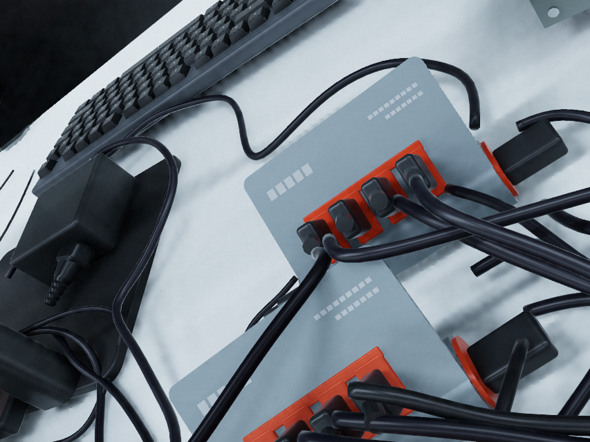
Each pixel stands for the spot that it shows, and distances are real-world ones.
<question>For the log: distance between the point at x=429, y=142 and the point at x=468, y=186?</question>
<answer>23 mm</answer>
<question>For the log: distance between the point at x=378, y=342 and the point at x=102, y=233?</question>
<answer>290 mm</answer>
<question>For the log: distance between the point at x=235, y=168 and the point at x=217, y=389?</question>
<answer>222 mm</answer>
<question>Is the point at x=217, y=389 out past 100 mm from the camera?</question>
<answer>Yep</answer>
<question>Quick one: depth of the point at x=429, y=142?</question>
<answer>249 mm</answer>
